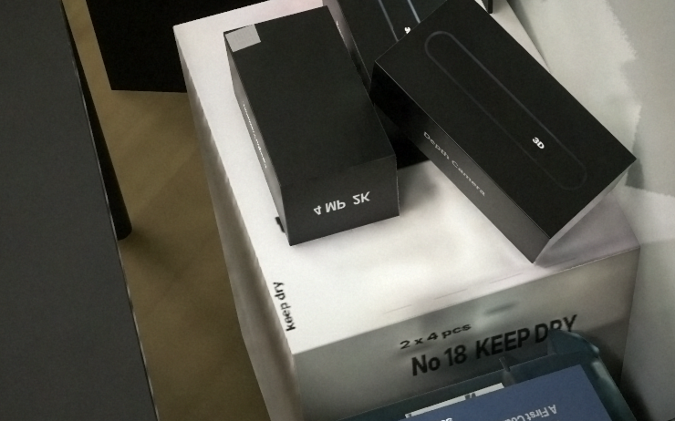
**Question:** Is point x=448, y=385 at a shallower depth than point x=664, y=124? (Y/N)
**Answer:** N

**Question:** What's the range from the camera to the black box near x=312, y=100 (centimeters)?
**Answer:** about 115.2 centimetres

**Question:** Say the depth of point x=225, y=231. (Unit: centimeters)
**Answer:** about 146.0 centimetres

